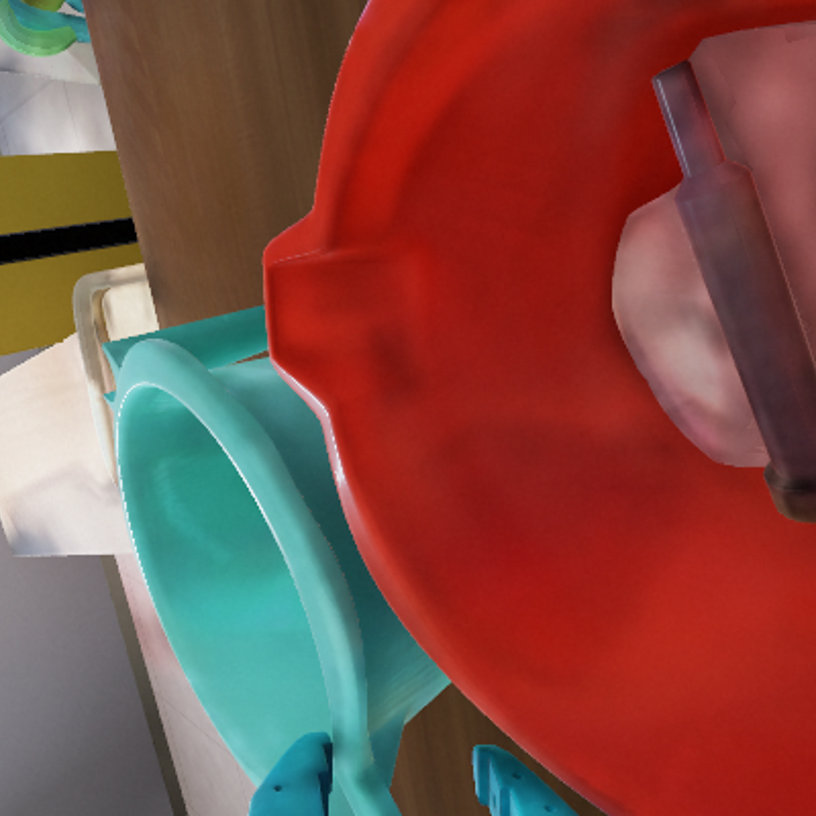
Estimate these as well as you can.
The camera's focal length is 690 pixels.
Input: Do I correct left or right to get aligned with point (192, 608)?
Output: Left.
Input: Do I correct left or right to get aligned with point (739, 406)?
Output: Right.
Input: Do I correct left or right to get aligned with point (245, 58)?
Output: Left.
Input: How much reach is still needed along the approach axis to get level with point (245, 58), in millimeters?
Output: 173 mm.
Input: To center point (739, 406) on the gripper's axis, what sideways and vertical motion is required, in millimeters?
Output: 79 mm right and 70 mm up.
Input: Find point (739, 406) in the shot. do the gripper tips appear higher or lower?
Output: Lower.
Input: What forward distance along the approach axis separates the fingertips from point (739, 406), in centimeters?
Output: 2.2 cm.
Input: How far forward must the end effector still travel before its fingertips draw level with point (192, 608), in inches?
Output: 3.5 in.
